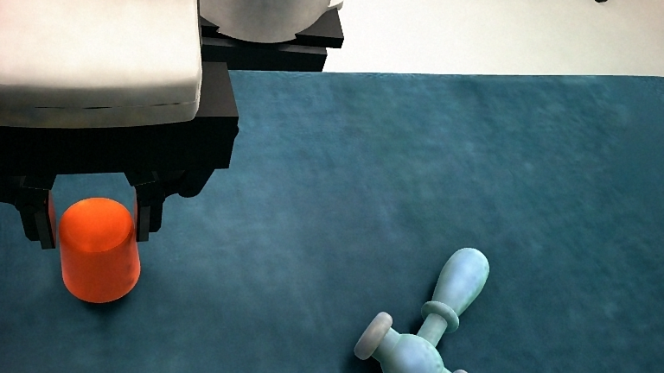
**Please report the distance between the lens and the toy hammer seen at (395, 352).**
368mm

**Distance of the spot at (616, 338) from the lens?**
453mm

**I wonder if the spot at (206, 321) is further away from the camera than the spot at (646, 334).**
no

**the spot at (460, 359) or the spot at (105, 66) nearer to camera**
the spot at (105, 66)

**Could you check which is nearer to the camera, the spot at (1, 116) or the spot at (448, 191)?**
the spot at (1, 116)

